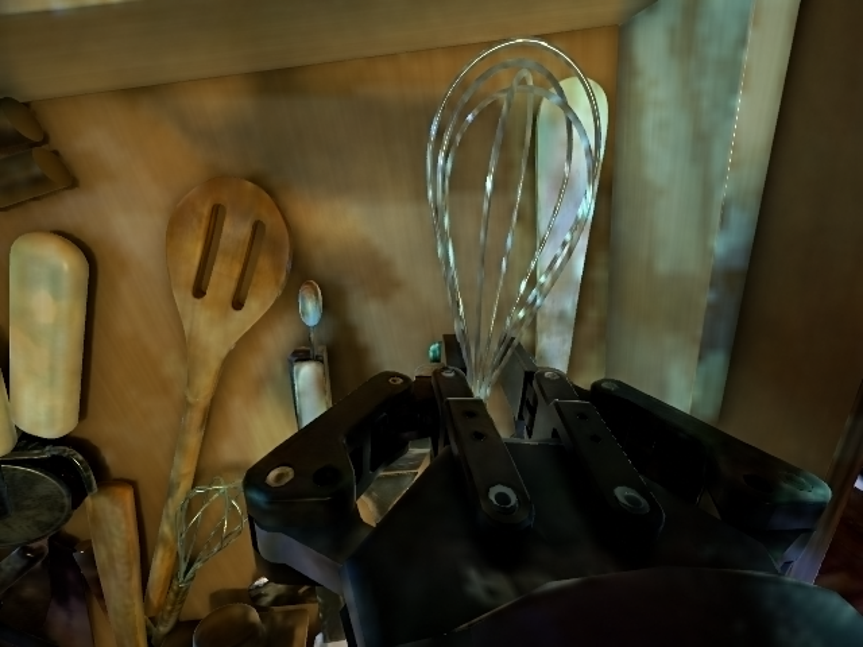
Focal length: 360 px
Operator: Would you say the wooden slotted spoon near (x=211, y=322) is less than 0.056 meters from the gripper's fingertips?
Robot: no
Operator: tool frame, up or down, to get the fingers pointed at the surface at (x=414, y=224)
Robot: up
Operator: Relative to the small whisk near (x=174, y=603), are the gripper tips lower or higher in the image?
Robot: higher
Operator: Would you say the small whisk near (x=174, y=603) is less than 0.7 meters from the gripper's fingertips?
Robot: yes
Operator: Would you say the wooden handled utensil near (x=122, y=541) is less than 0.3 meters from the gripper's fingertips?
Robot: yes
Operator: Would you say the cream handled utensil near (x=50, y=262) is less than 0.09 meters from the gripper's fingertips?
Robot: no
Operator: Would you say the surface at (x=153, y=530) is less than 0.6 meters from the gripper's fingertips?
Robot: yes
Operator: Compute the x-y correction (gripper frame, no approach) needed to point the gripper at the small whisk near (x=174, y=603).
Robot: 0.195 meters left; 0.189 meters down
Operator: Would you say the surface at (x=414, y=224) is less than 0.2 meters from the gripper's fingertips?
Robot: yes
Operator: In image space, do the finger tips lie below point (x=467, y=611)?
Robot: no
